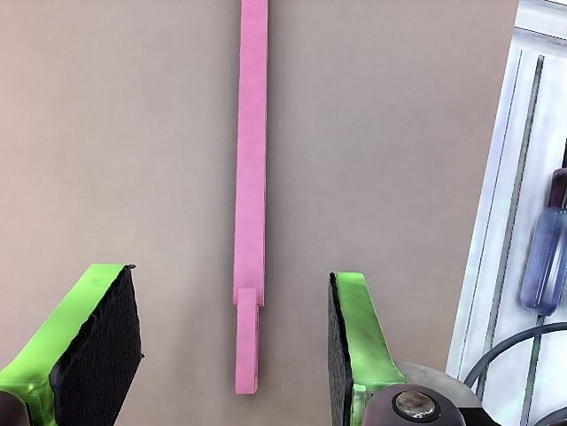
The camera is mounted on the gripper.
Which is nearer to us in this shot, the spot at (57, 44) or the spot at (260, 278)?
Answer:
spot at (260, 278)
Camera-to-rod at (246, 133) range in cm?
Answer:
17.5
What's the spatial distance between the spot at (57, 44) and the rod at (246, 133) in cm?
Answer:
9.1
